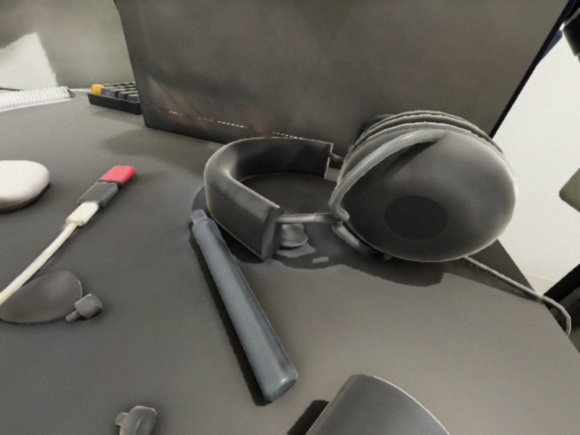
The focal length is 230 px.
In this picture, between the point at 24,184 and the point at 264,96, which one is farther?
the point at 264,96

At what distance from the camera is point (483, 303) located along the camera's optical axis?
14.7 cm

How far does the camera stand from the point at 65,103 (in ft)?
1.315

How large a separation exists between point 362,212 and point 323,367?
0.087 meters

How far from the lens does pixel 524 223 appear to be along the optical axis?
3.687 feet

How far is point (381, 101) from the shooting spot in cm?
24.6

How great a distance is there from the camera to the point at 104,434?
8.1 cm

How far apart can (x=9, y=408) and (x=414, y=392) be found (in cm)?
15.6

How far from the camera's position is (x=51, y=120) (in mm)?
328

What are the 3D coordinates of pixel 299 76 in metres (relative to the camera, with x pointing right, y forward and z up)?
(0.010, 0.255, 0.154)

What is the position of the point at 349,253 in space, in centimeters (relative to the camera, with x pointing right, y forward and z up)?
(4.4, 17.1, -2.6)

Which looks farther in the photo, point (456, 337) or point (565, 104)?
point (565, 104)

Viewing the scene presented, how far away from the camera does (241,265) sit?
15.0 cm

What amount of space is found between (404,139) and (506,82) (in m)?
0.192

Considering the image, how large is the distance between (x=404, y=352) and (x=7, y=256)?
0.226 metres

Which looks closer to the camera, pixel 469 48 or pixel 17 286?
pixel 17 286

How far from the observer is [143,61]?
29.5 centimetres
